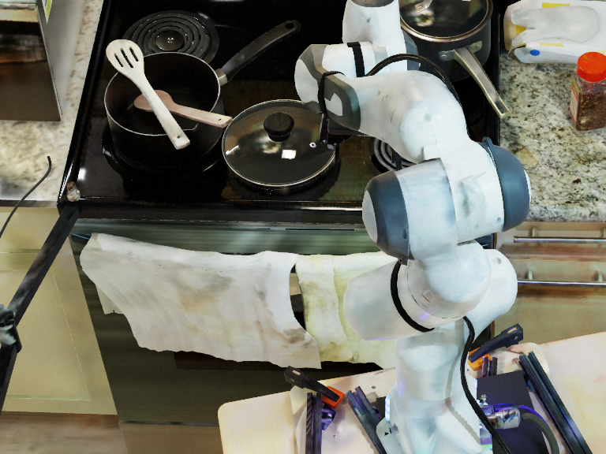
How far is pixel (511, 16) from where the picture was taken?
A: 12.32 m
B: 6.14 m
C: 3.06 m
D: 24.72 m
C
The disposable glove at (568, 24) from the wooden utensil at (185, 113), distance?
A: 0.49 m
B: 0.32 m
C: 0.21 m
D: 0.75 m
D
What depth does the camera see the wooden utensil at (185, 113) at?
A: 1.45 m
B: 0.38 m
C: 0.74 m
D: 2.85 m
D
The disposable glove at (568, 24) is how far from the camera?
A: 1.46 m
B: 0.71 m
C: 3.04 m
C
Estimate how far pixel (155, 289) lies from pixel (230, 19) in the physical scene.
A: 0.88 m
B: 0.57 m
B
In this picture, how far from the camera is the white dish towel at (237, 311)?
A: 0.52 m
B: 0.93 m
C: 2.92 m
D: 1.65 m
C
I'm trying to figure out if pixel (418, 326) or pixel (155, 289) is closer to the camera. Which?
A: pixel (418, 326)
B: pixel (155, 289)
A
Compute the depth of pixel (207, 281) in camera coordinates.
A: 2.86 m
B: 5.29 m
A
